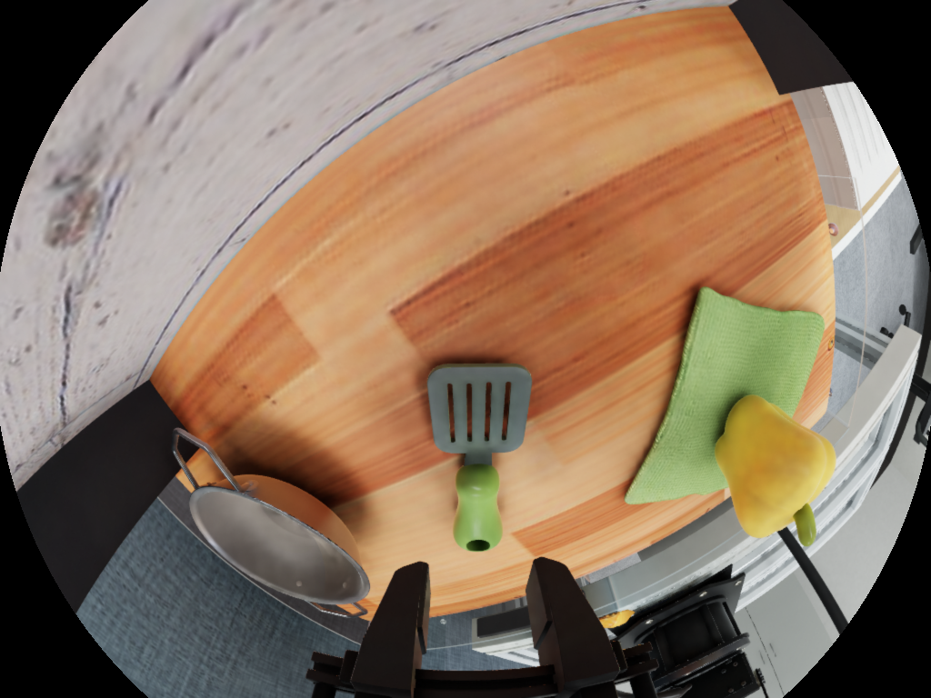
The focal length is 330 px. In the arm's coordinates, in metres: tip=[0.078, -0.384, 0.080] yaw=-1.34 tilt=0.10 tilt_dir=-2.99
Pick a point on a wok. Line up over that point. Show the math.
Wok: at (299, 531)
Spot straight below the gripper: (479, 532)
Offset right in the picture ≈ -0.101 m
Offset up in the picture ≈ -0.041 m
Picture right, in the arm's axes = (cos(yaw), sin(yaw)) = (cos(-1.34), sin(-1.34)) = (0.229, -0.973)
Picture up, in the arm's axes = (-sin(yaw), cos(yaw)) = (0.973, 0.229)
Move = offset right * picture right + offset up * picture up = -0.101 * (0.229, -0.973) + (-0.041) * (0.973, 0.229) = (-0.063, 0.089) m
New position = tip + move = (0.078, -0.384) + (-0.063, 0.089) = (0.015, -0.295) m
Distance to move = sqrt((-0.063)^2 + 0.089^2) = 0.109 m
Lined up to begin with (within 0.02 m)? 0.109 >= 0.02, so no
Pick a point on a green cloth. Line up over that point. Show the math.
Green cloth: at (704, 393)
Spot straight below the gripper: (479, 532)
Offset right in the picture ≈ 0.091 m
Offset up in the picture ≈ 0.056 m
Picture right, in the arm's axes = (cos(yaw), sin(yaw)) = (cos(-1.34), sin(-1.34)) = (0.229, -0.973)
Picture up, in the arm's axes = (-sin(yaw), cos(yaw)) = (0.973, 0.229)
Move = offset right * picture right + offset up * picture up = 0.091 * (0.229, -0.973) + 0.056 * (0.973, 0.229) = (0.075, -0.076) m
New position = tip + move = (0.078, -0.384) + (0.075, -0.076) = (0.153, -0.460) m
Distance to move = sqrt(0.075^2 + (-0.076)^2) = 0.107 m
Lined up to begin with (within 0.02 m)? 0.107 >= 0.02, so no
